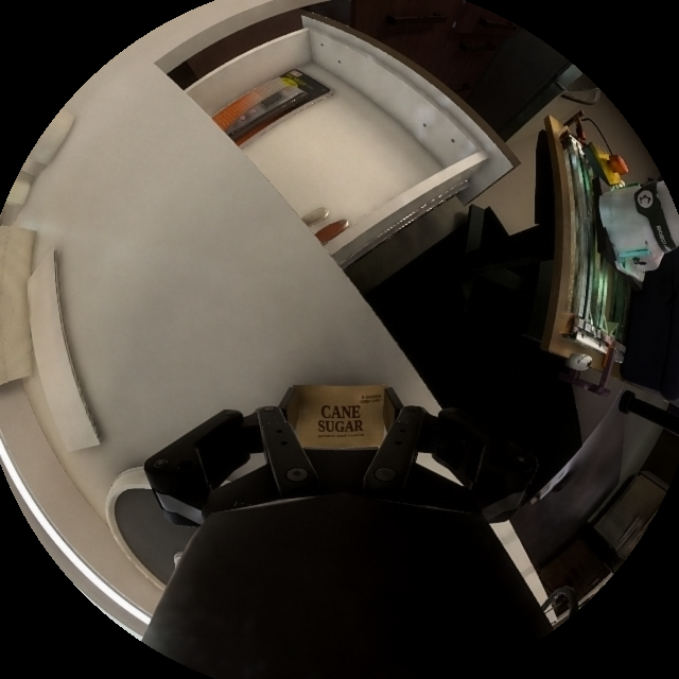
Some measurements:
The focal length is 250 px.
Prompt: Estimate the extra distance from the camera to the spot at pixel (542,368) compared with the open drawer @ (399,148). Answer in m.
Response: 0.768 metres

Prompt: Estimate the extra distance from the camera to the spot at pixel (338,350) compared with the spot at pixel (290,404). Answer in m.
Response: 0.048 metres

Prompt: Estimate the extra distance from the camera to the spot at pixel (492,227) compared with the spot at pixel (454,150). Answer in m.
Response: 0.727 metres

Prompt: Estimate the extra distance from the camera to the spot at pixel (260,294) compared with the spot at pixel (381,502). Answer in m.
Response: 0.144 metres

